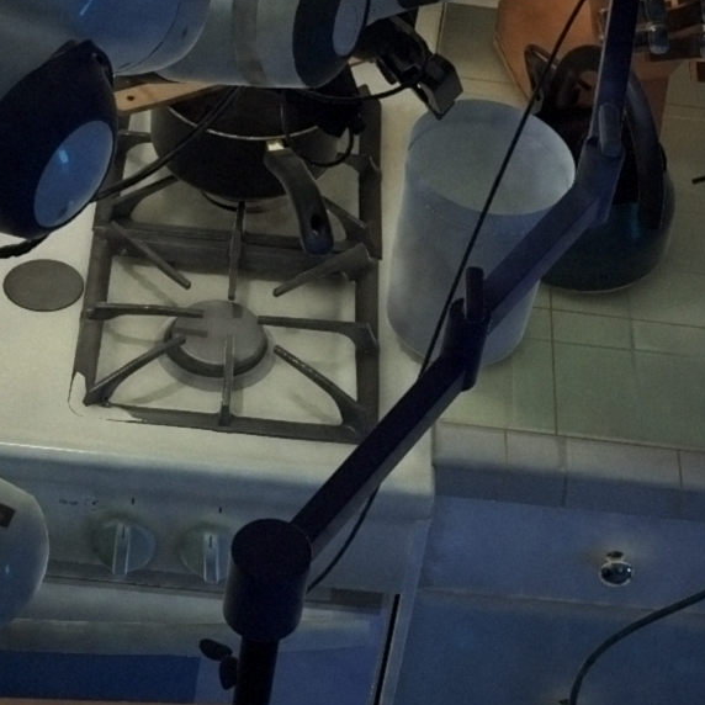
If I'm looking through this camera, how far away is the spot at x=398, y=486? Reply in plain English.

It's about 2.01 m away.

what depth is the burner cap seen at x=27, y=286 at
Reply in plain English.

Roughly 2.13 m.

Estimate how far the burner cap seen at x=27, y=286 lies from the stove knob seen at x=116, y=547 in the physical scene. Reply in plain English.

About 0.27 m.

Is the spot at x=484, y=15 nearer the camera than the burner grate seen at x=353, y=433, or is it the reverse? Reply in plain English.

The burner grate seen at x=353, y=433, it seems.

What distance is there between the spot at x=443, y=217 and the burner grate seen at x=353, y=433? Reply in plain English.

Just about 0.21 m.

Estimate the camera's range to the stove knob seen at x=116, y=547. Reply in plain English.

Approximately 2.01 m.

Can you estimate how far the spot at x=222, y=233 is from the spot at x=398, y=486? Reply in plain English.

They're about 0.33 m apart.

